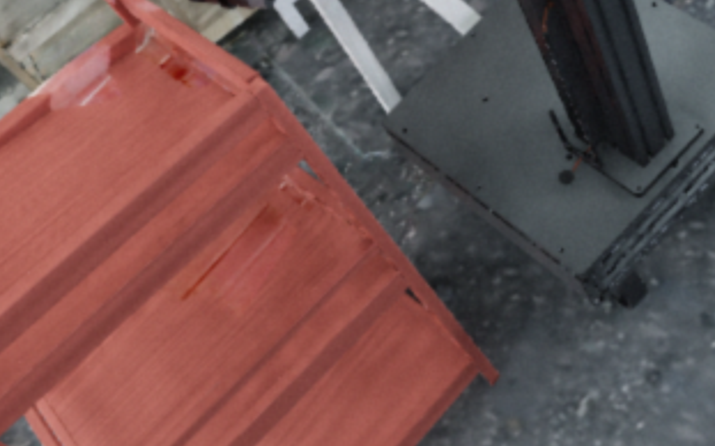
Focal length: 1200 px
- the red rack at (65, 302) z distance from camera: 1.64 metres.
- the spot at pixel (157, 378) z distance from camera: 2.04 metres.
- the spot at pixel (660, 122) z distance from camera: 2.04 metres.
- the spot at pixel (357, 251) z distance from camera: 1.93 metres.
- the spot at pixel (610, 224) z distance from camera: 2.06 metres.
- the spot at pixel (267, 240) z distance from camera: 2.11 metres.
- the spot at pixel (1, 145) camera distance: 1.83 metres.
